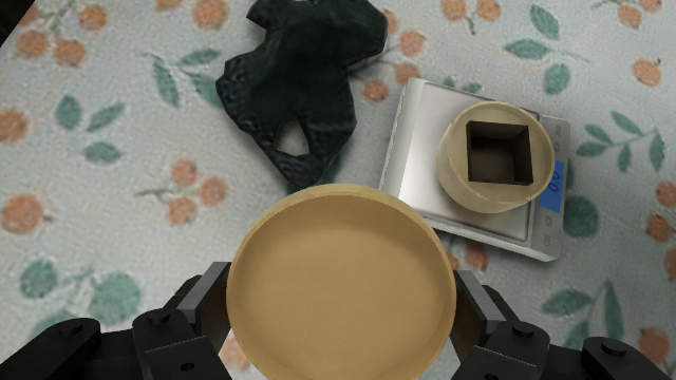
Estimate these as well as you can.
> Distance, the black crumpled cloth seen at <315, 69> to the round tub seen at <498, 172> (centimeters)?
They're about 14.5 cm apart.
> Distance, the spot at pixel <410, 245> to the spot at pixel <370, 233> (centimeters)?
They're about 1.4 cm apart.
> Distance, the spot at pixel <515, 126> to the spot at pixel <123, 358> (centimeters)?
They're about 24.7 cm apart.
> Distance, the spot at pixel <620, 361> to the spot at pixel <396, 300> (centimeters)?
They're about 6.7 cm apart.
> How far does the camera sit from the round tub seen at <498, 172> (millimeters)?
Close to 280 mm.
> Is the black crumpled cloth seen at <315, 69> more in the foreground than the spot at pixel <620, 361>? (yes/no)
No
